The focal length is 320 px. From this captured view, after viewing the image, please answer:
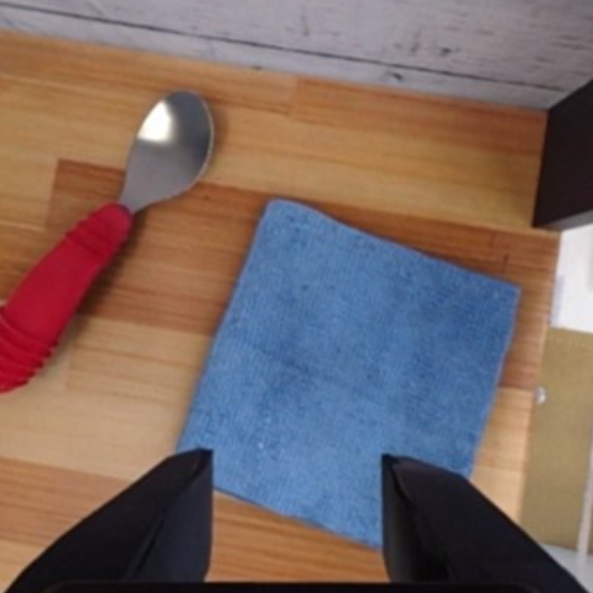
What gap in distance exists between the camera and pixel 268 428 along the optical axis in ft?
0.403

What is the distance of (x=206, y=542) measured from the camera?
0.248 feet

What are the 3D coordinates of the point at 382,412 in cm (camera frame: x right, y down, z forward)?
(3.1, 4.0, 12.3)

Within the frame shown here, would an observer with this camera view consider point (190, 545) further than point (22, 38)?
No

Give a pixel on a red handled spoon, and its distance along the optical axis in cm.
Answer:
(35, 312), 11.1 cm

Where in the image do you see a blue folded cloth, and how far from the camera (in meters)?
(292, 392), 0.123 meters

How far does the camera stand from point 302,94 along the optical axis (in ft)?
0.398

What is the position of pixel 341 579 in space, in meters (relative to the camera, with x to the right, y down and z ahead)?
(0.017, 0.104, 0.134)

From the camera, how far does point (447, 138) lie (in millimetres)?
123

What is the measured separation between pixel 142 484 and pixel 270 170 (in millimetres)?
105

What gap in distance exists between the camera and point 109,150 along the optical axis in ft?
0.402

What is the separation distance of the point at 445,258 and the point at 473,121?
2.20 inches

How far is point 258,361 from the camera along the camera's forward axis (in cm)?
12.2

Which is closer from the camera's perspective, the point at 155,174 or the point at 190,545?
the point at 190,545

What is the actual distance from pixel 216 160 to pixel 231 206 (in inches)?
0.77

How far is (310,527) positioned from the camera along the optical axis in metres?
0.132

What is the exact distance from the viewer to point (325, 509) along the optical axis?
4.92 inches

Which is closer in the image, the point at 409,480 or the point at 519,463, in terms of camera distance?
the point at 409,480

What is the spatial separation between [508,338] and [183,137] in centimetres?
14.3
